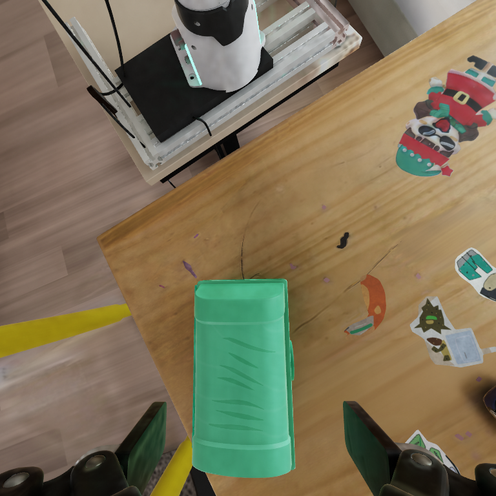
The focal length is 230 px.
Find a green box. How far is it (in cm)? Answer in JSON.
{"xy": [224, 357], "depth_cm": 16.2}
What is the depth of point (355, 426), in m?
0.101
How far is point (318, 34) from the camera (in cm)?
50.5
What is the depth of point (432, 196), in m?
0.256
